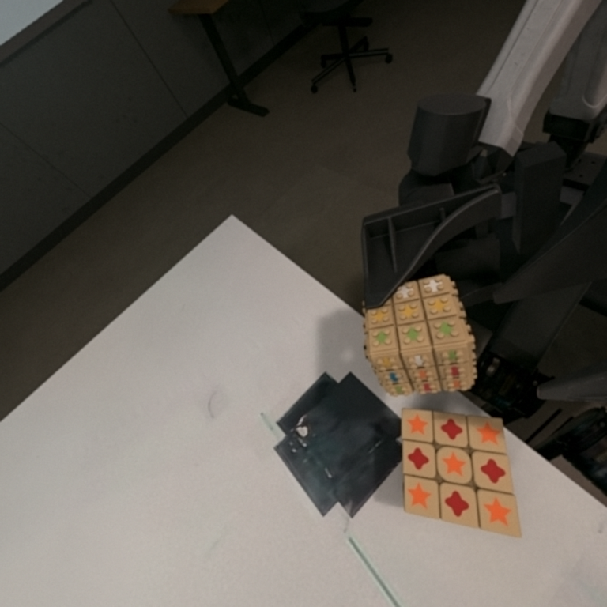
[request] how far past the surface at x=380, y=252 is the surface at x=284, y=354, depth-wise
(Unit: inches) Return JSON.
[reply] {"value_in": 9}
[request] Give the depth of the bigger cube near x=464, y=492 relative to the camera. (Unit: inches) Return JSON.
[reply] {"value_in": 10}
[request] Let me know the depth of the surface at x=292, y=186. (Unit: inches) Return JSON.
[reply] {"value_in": 73}
